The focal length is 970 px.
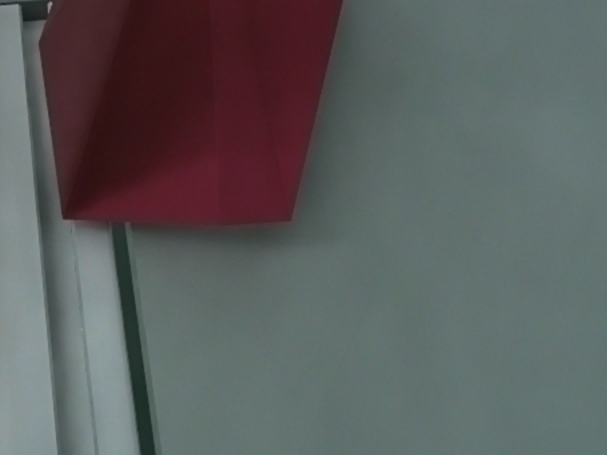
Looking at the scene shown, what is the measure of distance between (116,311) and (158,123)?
51 mm

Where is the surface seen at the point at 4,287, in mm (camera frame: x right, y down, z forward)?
(-78, 16, 250)

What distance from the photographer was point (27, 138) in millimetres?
270

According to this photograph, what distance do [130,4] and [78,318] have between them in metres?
0.098

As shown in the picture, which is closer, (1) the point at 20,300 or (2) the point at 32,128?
(1) the point at 20,300

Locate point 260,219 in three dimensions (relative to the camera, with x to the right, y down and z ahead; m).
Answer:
(-0.011, -0.002, 0.241)

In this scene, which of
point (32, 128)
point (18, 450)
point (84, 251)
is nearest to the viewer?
point (18, 450)

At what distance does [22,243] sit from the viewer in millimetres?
256

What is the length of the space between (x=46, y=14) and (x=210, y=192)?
0.102 meters

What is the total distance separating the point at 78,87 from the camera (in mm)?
231

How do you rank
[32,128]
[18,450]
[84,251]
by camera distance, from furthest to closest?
[32,128], [84,251], [18,450]

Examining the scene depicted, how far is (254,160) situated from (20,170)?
6.8 cm

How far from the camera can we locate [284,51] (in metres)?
0.272

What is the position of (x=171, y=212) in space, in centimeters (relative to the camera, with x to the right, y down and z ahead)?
(-3.3, -0.4, 24.2)

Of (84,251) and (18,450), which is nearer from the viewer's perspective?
(18,450)

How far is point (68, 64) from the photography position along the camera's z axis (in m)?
0.211

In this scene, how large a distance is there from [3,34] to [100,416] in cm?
12.0

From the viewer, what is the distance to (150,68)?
0.272m

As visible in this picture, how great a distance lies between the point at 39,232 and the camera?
259 millimetres

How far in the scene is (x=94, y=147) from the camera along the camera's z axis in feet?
0.872

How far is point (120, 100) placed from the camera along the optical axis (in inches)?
10.67
